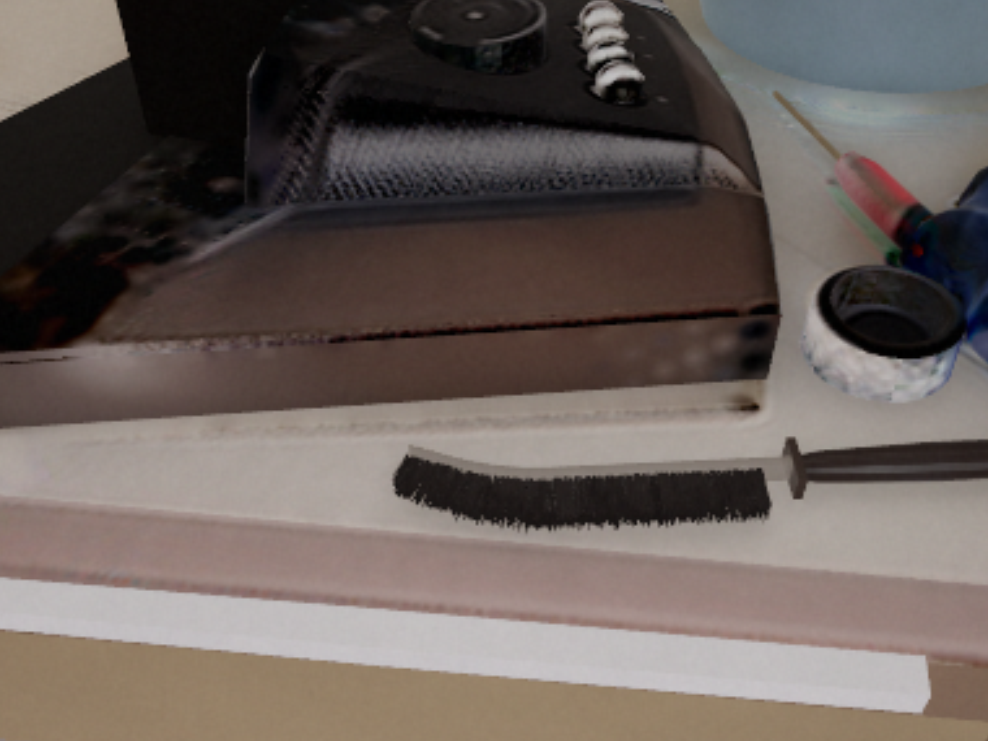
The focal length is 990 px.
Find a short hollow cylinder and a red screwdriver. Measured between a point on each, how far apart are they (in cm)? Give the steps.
Short hollow cylinder: at (916, 349), depth: about 34.2 cm
Red screwdriver: at (874, 196), depth: about 42.0 cm
Difference across the image: about 7.2 cm
Depth difference = 42.0 - 34.2 = 7.8 cm
Total distance = sqrt(difference across the image^2 + depth difference^2) = sqrt(7.2^2 + 7.8^2) = 10.6 cm
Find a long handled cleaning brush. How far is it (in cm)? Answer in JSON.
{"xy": [692, 482], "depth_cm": 31.8}
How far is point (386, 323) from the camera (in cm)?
33.8
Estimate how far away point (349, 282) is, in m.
0.35
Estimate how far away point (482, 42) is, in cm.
37.4
